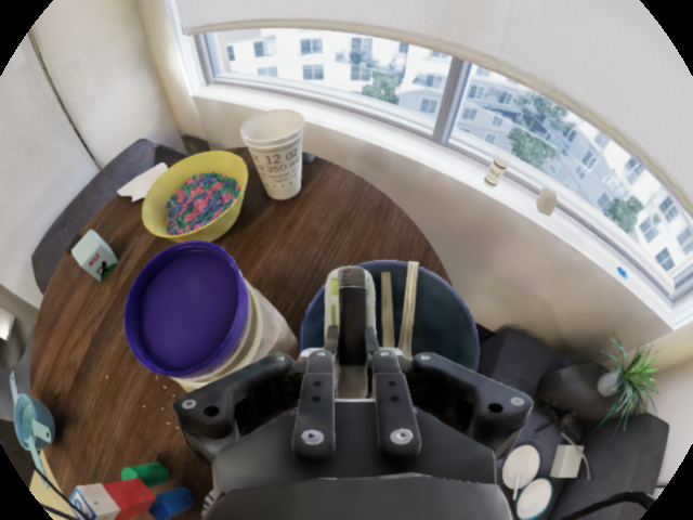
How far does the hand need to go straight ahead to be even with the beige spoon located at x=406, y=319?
approx. 10.4 cm

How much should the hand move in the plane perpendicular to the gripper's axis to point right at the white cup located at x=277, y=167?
left: 9.8 cm, up: 14.5 cm

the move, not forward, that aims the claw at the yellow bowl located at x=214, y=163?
left: 22.3 cm, up: 17.2 cm

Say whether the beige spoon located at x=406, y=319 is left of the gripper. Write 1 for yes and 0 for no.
0

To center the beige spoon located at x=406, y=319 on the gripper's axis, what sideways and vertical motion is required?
right: 6.0 cm, down: 2.9 cm

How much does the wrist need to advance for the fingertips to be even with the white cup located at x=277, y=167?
approx. 20.9 cm

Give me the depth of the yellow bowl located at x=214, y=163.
approx. 39.4 cm

